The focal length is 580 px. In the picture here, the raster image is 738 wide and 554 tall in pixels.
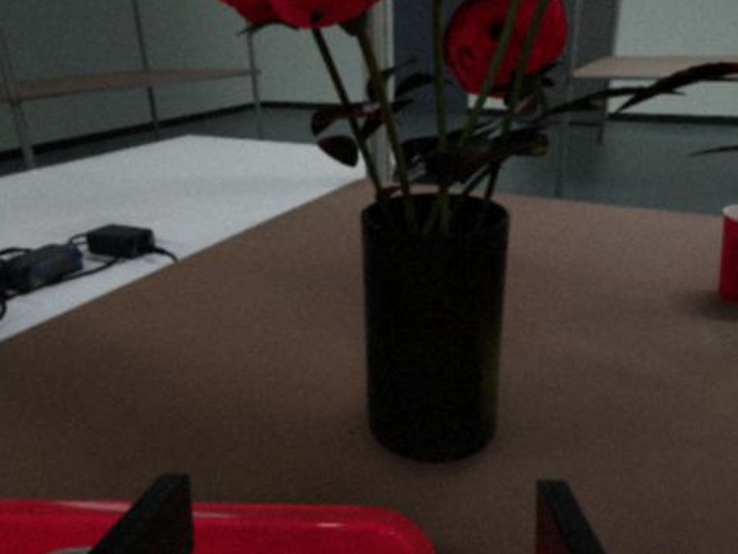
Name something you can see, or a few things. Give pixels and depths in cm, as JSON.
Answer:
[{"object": "power brick", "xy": [39, 263], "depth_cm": 69.6}]

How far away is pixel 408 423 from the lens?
38.1cm

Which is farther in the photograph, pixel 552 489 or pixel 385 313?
pixel 385 313

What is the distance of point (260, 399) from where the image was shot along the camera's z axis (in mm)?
465

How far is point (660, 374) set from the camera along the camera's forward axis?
1.576 ft

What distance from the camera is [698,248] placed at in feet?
2.429

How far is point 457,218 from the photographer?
41.0 centimetres

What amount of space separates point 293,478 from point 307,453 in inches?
0.98

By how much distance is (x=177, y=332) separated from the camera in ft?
1.881

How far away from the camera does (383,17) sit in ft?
3.380

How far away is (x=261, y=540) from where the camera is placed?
1.010ft

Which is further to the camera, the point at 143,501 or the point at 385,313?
the point at 385,313

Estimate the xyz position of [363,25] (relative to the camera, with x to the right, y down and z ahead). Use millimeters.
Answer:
(-2, -103, 239)

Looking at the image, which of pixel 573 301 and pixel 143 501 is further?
pixel 573 301

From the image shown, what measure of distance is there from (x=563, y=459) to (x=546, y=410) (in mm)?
54

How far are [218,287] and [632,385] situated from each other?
17.39 inches

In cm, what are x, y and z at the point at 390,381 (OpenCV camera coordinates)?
(1.4, 6.7, 37.7)

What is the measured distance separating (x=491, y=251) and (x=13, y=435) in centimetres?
37.1
